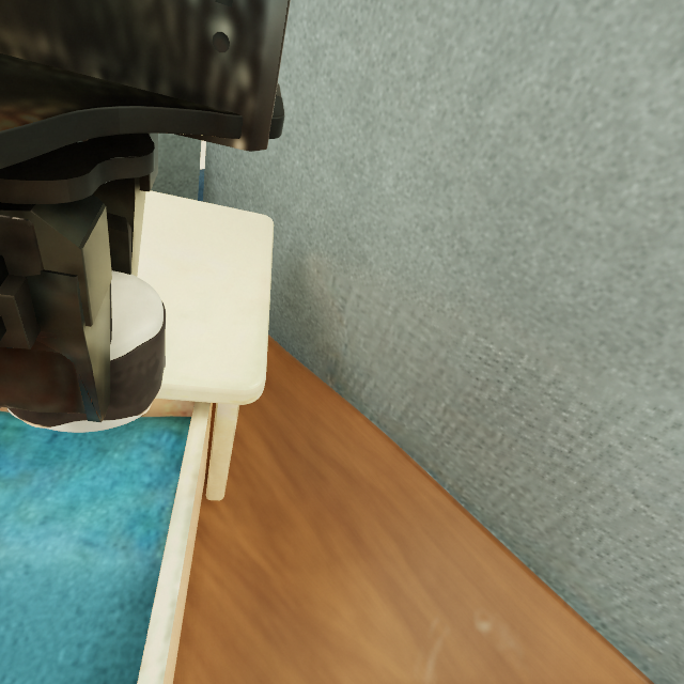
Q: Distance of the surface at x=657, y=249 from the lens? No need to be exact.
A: 16 centimetres
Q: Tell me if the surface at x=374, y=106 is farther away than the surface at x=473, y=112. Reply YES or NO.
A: YES
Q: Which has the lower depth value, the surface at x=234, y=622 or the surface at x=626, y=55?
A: the surface at x=626, y=55
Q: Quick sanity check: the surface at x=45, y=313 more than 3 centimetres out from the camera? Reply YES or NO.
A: YES
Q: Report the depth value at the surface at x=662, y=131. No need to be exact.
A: 15 centimetres
